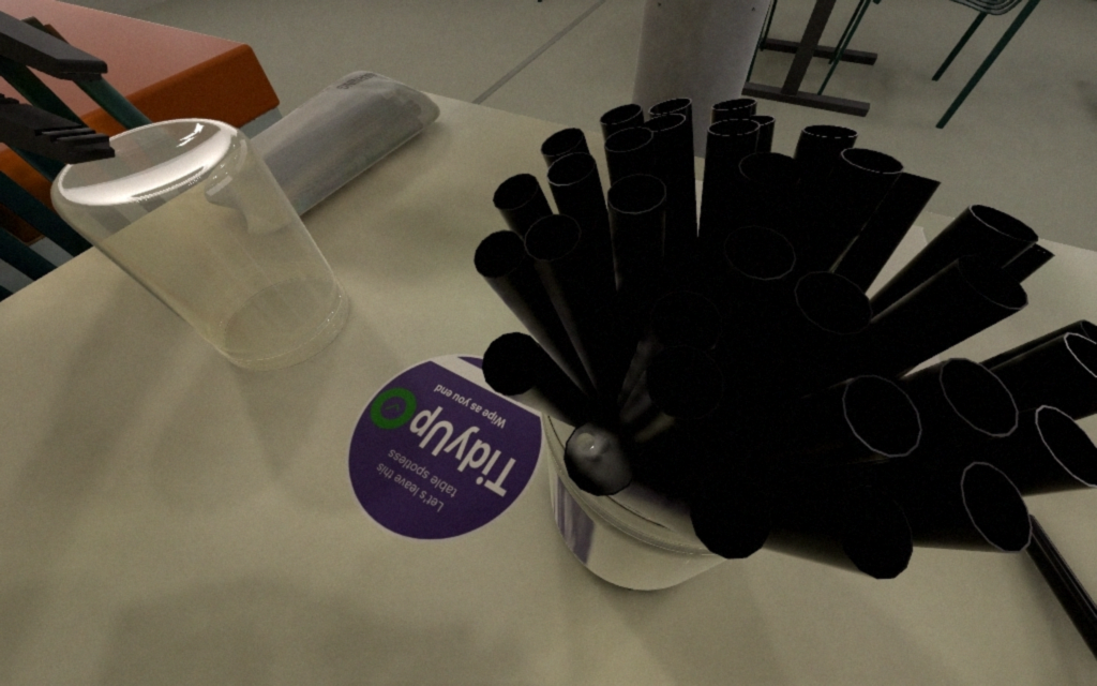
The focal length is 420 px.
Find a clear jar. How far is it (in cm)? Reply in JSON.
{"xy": [265, 262], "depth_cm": 24.2}
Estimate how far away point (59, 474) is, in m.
0.258
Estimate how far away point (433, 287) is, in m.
0.341
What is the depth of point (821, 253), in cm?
7.0
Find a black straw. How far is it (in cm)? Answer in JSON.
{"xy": [812, 518], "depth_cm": 5.8}
